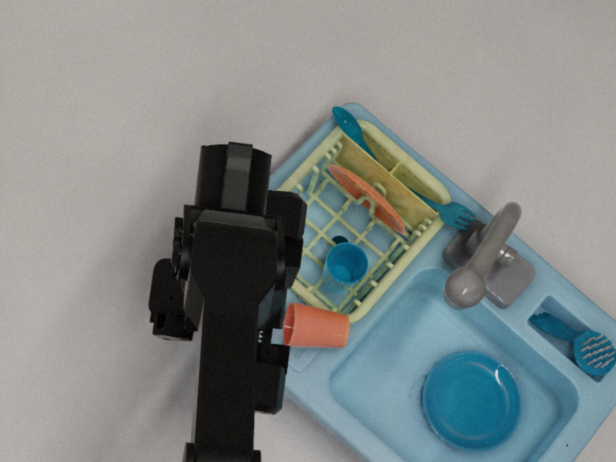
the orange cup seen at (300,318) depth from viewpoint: 1.35 m
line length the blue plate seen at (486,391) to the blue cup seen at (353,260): 0.18 m
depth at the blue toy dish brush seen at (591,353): 1.42 m
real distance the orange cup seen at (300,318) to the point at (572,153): 0.42 m
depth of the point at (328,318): 1.36 m
